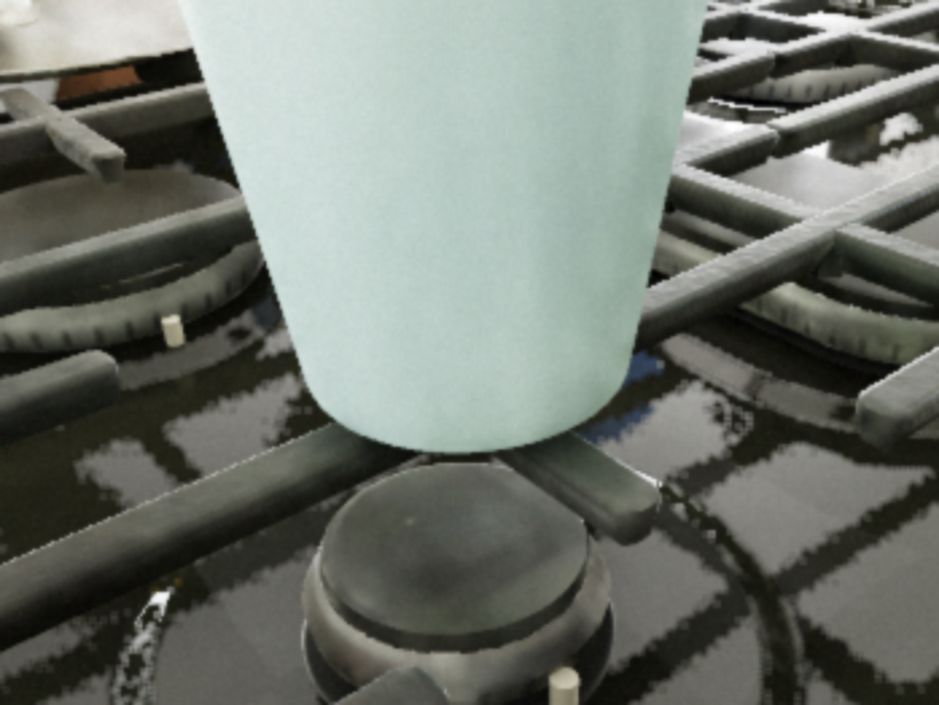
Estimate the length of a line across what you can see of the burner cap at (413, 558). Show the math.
Real span ≈ 5.1 cm
Edges: (318, 558), (588, 558)
Span in pixels = 588 − 318 = 270 px
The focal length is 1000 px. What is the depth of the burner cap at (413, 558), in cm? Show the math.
Distance from the camera = focal length × real span ÷ span in pixels = 1000 × 5.1 ÷ 270 = 18.9 cm
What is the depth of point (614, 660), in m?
0.198
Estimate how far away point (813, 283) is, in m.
0.280
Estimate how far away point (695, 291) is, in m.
0.197
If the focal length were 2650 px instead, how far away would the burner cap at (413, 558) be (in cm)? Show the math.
Distance from the camera = focal length × real span ÷ span in pixels = 2650 × 5.1 ÷ 270 = 50.1 cm
